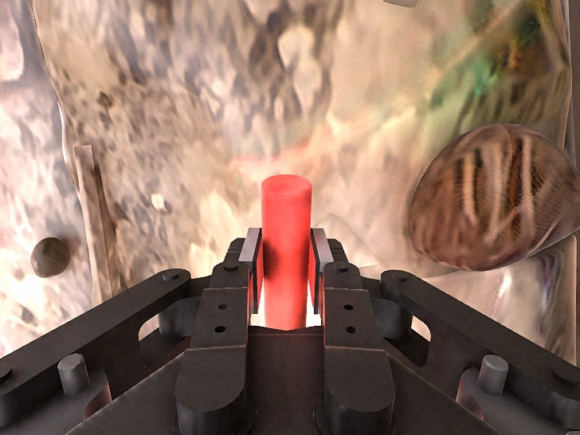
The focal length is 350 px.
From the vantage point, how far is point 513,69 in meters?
0.392

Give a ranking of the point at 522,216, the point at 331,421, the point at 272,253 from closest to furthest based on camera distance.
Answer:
the point at 331,421 < the point at 272,253 < the point at 522,216

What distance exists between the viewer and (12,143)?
0.647 metres

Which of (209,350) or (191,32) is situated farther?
(191,32)

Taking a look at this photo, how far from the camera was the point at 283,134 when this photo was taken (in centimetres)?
42.1

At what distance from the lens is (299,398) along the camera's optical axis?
0.069 metres

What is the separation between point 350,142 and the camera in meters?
0.403

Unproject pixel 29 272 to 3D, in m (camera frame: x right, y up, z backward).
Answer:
(-0.509, -0.108, -0.687)

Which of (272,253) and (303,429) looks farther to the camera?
(272,253)

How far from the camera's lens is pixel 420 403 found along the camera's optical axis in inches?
2.68

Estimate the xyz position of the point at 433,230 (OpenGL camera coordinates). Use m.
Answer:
(0.154, -0.014, -0.376)

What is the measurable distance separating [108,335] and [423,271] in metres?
0.386

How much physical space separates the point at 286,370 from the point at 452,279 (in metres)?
0.394

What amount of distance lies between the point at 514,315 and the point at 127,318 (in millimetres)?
485

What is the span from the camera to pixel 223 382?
0.062 metres

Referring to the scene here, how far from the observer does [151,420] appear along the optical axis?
0.064 m

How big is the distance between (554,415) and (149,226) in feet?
1.938
